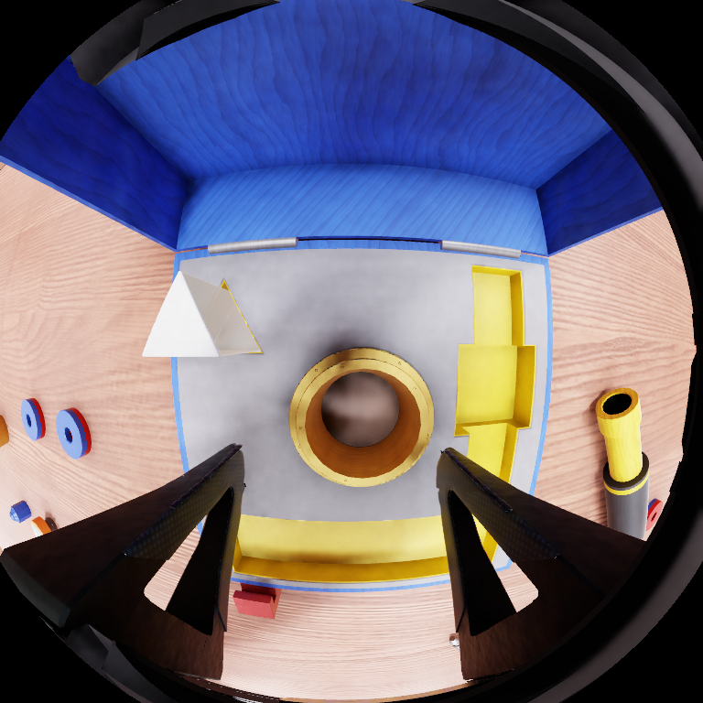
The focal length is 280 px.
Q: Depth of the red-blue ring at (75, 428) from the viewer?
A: roughly 12.6 centimetres
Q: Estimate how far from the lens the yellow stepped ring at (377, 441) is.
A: roughly 12.7 centimetres
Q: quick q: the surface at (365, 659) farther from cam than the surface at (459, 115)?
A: yes
